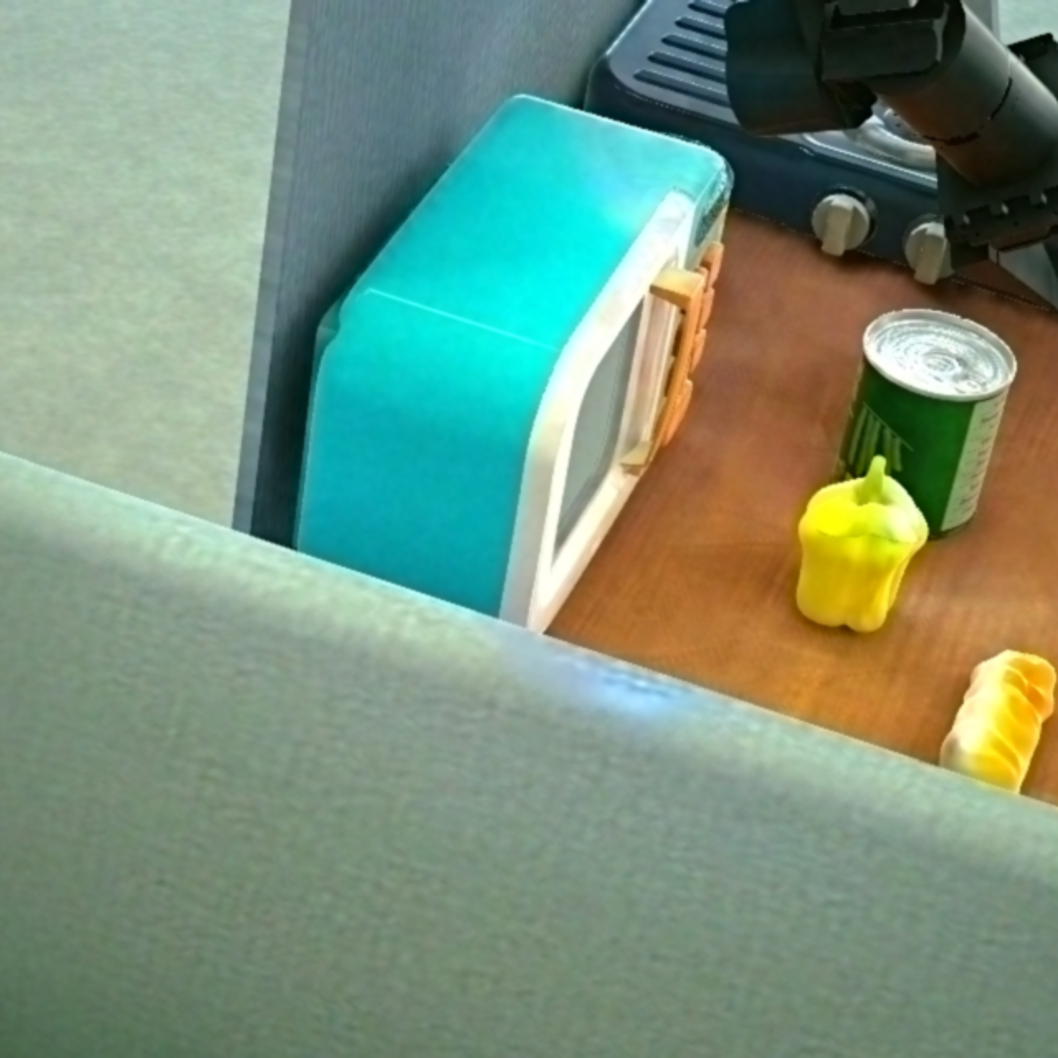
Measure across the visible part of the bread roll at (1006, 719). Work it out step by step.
Real size ≈ 3.5 cm
Opposite edges: (963, 701), (1039, 733)
Size in pixels = sqrt((1039 - 963)^2 + (733 - 701)^2) = 82 px
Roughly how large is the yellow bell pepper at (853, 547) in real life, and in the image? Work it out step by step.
Real size ≈ 6.9 cm
Opposite edges: (816, 621), (889, 478)
Size in pixels = sqrt((889 - 816)^2 + (621 - 478)^2) = 161 px
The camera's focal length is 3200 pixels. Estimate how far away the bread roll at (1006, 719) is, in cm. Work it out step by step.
Distance from the camera = focal length * real size / size in pixels = 3200 * 3.5 / 82 = 136.6 cm
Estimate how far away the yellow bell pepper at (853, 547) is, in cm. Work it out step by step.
Distance from the camera = focal length * real size / size in pixels = 3200 * 6.9 / 161 = 137.1 cm
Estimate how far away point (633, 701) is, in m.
1.11
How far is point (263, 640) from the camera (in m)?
1.14
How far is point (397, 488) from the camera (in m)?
1.27
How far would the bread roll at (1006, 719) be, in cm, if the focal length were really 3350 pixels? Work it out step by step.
Distance from the camera = focal length * real size / size in pixels = 3350 * 3.5 / 82 = 143.0 cm
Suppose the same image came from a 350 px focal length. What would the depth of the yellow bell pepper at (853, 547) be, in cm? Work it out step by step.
Distance from the camera = focal length * real size / size in pixels = 350 * 6.9 / 161 = 15.0 cm
